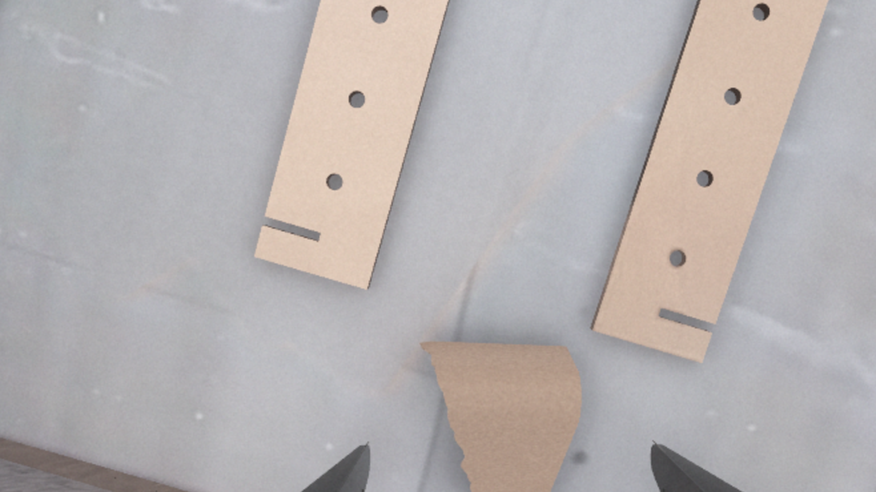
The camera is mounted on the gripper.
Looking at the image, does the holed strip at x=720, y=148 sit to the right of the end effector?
yes
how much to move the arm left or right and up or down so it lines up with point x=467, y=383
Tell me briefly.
Adjust 0.4 in left and 0.5 in up.
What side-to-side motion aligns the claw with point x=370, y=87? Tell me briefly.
1.5 in left to line up with point x=370, y=87.
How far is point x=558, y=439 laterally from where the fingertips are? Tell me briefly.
0.6 in right, more or less.
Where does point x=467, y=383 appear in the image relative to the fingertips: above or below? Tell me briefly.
In the image, point x=467, y=383 is above the fingertips.
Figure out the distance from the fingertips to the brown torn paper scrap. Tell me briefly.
1.0 in from the fingertips.
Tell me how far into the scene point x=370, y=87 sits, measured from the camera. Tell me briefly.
Roughly 5.7 in.
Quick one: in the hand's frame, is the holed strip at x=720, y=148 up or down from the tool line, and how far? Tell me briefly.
It's 2.9 in up.
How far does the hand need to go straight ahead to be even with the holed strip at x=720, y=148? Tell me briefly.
1.4 in forward.
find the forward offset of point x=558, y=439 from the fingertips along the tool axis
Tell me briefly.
0.5 in ahead.
